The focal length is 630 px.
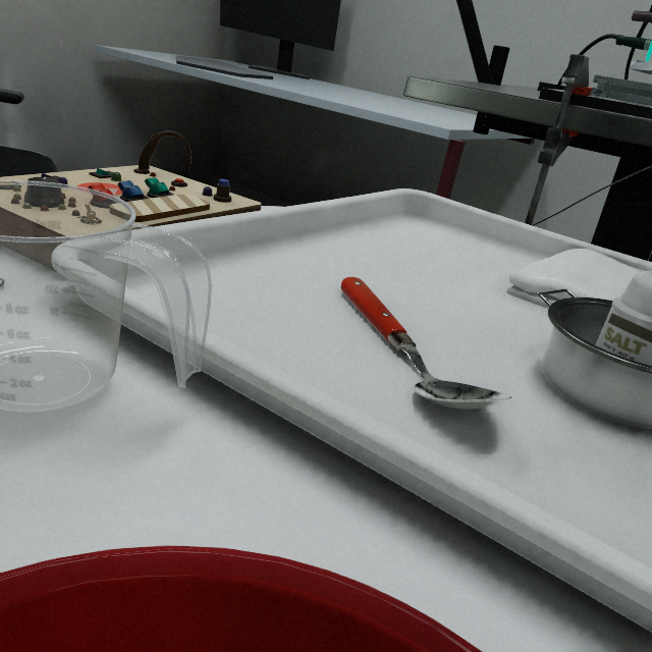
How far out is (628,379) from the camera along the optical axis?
1.067 feet

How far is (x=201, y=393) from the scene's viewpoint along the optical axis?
1.021 ft

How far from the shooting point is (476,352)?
392 millimetres

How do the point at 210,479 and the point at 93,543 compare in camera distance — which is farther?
the point at 210,479

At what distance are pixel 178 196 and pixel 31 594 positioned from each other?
419 mm

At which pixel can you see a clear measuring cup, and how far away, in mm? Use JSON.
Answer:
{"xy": [51, 241], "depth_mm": 231}

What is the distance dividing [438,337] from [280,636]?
0.942 feet

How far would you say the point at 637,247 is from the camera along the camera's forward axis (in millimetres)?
882

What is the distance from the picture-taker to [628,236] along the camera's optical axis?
884mm

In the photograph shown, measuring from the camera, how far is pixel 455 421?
1.037ft

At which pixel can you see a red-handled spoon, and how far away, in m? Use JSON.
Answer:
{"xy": [361, 296], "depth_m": 0.421}

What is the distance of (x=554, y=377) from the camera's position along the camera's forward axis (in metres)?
0.358

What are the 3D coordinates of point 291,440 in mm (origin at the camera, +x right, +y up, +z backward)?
(-16, -53, -287)

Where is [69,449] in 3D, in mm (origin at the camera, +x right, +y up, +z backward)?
(-106, -51, -258)

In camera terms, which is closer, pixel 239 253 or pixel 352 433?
pixel 352 433

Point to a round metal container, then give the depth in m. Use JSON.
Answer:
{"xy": [579, 332], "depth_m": 0.404}

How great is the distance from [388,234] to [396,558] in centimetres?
42.2

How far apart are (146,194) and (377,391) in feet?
0.962

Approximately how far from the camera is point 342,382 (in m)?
0.335

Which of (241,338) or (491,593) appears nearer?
(491,593)
